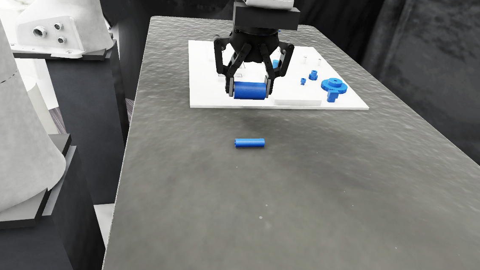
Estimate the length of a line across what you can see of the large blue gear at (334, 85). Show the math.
Physical size: about 6.1 cm
Edge pixels: (321, 83), (347, 87)
Apparent size = sqrt((347 - 321)^2 + (87 - 83)^2) = 26 px
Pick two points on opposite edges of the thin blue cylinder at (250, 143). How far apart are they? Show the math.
Physical size: about 5.0 cm
Edge pixels: (234, 143), (264, 143)
Apparent size = 264 - 234 = 30 px
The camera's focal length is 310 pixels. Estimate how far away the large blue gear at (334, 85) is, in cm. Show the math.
Depth = focal length * physical size / apparent size = 310 * 6.1 / 26 = 72.7 cm
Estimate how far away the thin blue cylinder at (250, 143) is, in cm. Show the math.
Depth = focal length * physical size / apparent size = 310 * 5.0 / 30 = 51.7 cm
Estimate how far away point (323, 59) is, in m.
0.895
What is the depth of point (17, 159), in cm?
35.1
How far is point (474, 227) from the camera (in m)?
0.431
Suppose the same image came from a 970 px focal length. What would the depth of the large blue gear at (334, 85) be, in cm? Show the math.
Depth = focal length * physical size / apparent size = 970 * 6.1 / 26 = 227.6 cm
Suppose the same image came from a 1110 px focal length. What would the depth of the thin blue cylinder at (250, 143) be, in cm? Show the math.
Depth = focal length * physical size / apparent size = 1110 * 5.0 / 30 = 185.0 cm
